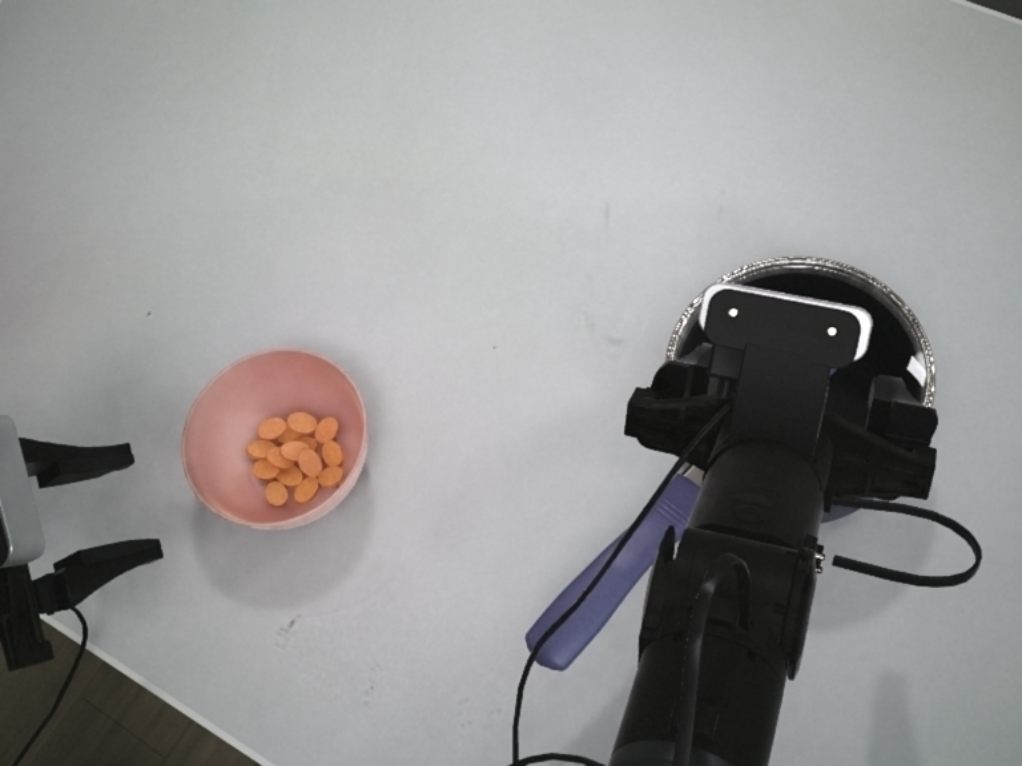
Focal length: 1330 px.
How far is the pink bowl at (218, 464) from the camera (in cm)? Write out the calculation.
Physical size ≈ 12.7 cm
Edge pixels: (182, 438), (366, 438)
Size in the image = 366 − 182 = 184 px
Depth = focal length × physical size / size in the image = 1330 × 12.7 / 184 = 91.8 cm
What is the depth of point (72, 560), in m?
0.759
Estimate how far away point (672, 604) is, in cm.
52.7
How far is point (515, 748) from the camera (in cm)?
74.0
